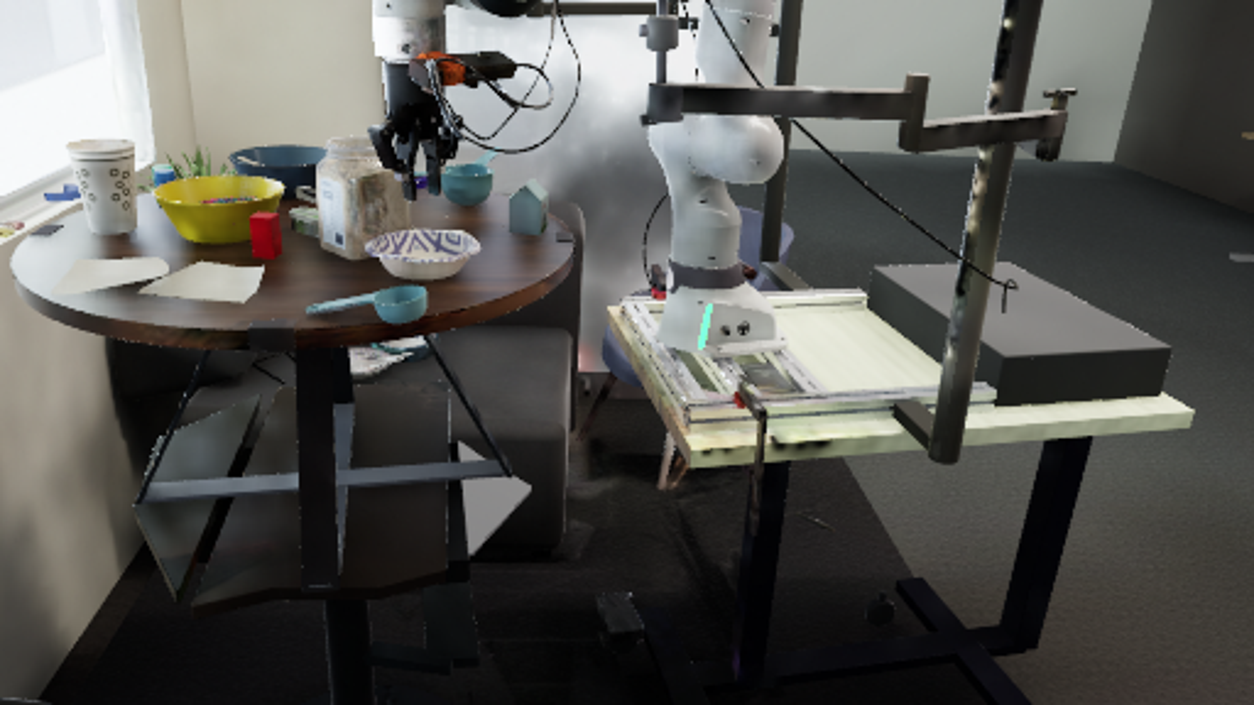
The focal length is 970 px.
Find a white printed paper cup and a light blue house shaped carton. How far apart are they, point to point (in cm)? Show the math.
White printed paper cup: pixel (118, 197), depth ≈ 136.7 cm
Light blue house shaped carton: pixel (527, 223), depth ≈ 148.1 cm
Difference across the image ≈ 56.7 cm
Depth difference = 148.1 - 136.7 = 11.4 cm
Straight-line distance = √(difference across the image² + depth difference²) = √(56.7² + 11.4²) = 57.8 cm
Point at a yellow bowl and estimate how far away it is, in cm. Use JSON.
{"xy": [177, 209], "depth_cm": 132.1}
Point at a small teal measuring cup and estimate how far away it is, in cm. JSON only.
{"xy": [410, 297], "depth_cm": 115.0}
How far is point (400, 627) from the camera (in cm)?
226.3
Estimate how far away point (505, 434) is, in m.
2.368
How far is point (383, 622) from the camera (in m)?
2.276
